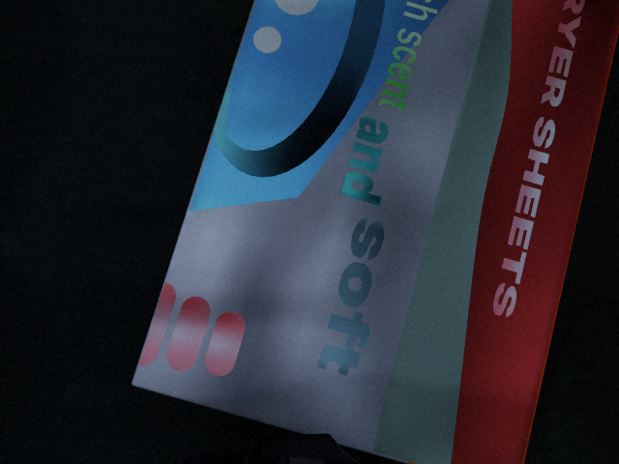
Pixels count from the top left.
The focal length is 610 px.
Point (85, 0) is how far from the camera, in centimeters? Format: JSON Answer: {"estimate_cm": 21.4}
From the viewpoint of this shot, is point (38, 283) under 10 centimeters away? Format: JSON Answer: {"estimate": false}
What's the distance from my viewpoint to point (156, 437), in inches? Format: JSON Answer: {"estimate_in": 7.7}
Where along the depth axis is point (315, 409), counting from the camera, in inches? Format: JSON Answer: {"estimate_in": 4.7}
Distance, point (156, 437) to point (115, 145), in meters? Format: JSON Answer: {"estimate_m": 0.098}
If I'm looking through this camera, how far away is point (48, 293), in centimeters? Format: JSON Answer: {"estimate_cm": 20.0}
